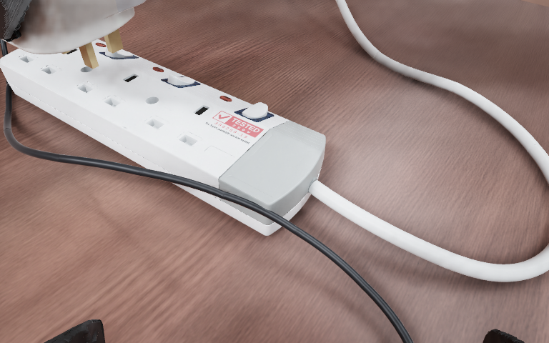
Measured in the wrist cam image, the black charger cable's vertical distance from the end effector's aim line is 0.030 metres up.
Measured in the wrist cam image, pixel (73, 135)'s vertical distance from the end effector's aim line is 0.024 metres up.
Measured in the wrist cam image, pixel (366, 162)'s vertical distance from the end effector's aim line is 0.009 metres up.
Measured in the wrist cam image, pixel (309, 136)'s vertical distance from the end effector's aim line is 0.028 metres up.
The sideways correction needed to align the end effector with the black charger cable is 0.112 metres left.
